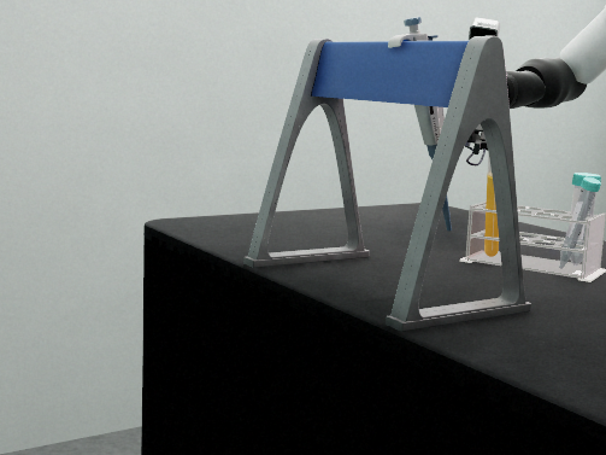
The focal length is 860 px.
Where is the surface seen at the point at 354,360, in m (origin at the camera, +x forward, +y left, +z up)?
(0.844, -0.051, -0.130)

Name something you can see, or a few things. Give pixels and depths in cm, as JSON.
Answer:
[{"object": "small centrifuge tube", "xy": [580, 214], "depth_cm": 102.2}, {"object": "test tube rack", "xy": [594, 261], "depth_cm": 106.0}]

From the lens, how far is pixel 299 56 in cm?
259.6

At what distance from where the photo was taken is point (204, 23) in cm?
241.3

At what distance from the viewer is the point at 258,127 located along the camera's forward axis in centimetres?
256.2

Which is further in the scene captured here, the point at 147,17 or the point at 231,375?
the point at 147,17

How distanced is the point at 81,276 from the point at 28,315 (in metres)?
0.168

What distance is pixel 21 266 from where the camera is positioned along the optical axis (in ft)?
7.401

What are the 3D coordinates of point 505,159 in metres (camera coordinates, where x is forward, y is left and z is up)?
(0.825, -0.195, 0.065)

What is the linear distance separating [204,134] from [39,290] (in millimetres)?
623

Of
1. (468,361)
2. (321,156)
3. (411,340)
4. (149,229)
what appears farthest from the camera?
(321,156)

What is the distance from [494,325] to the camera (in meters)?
0.826

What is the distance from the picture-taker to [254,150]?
101.12 inches

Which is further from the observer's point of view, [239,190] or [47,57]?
[239,190]

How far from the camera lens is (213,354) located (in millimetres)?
1109

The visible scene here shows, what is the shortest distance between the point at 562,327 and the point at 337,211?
68.6 cm

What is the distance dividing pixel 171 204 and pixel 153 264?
121.0 centimetres

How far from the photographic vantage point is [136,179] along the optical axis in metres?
2.385
